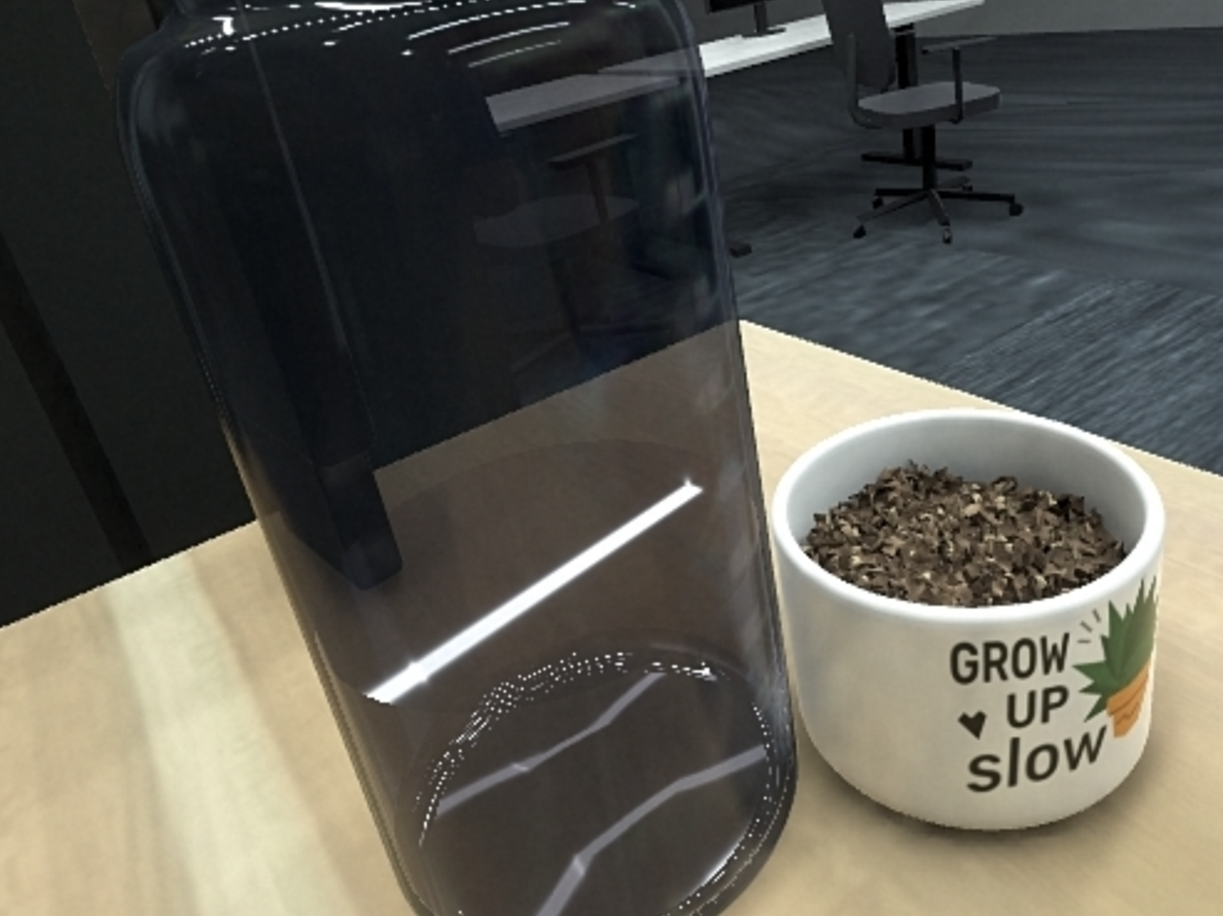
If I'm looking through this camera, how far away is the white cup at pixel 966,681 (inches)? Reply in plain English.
I'd say 6.8 inches.
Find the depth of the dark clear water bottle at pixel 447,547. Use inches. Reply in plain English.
5.3 inches, roughly.
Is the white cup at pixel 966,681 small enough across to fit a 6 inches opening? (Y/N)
Y
